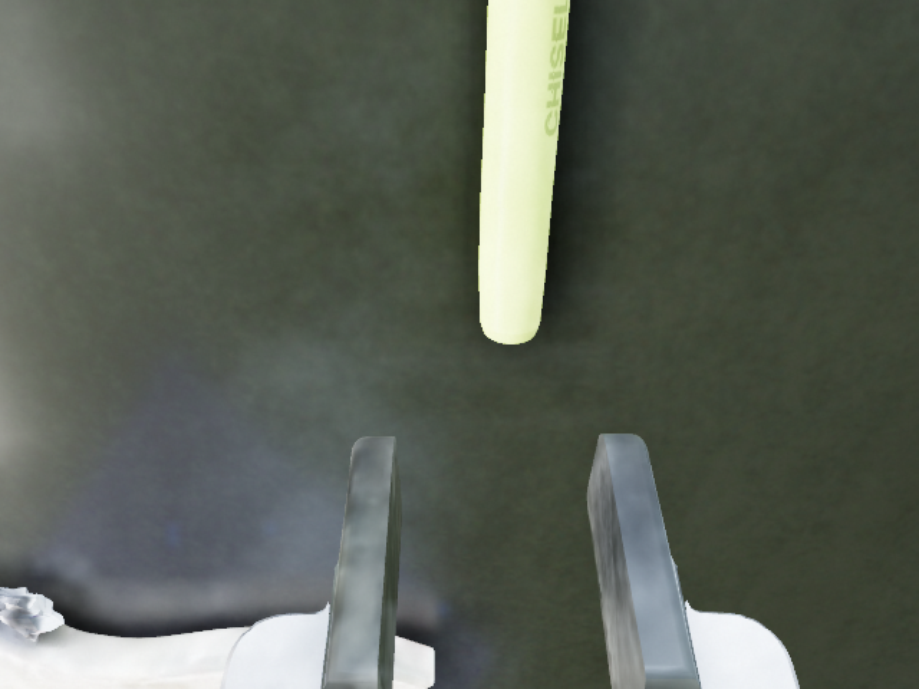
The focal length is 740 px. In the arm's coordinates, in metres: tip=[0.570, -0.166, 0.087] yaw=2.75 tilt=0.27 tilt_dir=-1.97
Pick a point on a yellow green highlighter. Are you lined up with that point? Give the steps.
Yellow green highlighter: pixel (513, 63)
Spot straight below the gripper: (486, 320)
Error right in the image ≈ 0.004 m
Error up in the image ≈ 0.057 m
Image right, in the arm's axes = (cos(yaw), sin(yaw)) = (cos(2.75), sin(2.75)) = (-0.924, 0.382)
Image up, in the arm's axes = (-sin(yaw), cos(yaw)) = (-0.382, -0.924)
Move = error right * image right + error up * image up = 0.004 * (-0.924, 0.382) + 0.057 * (-0.382, -0.924) = (-0.025, -0.051) m
New position = tip + move = (0.570, -0.166) + (-0.025, -0.051) = (0.545, -0.217) m
Length of the move = sqrt((-0.025)^2 + (-0.051)^2) = 0.057 m
Lined up (within 0.02 m)? 0.057 >= 0.02, so no
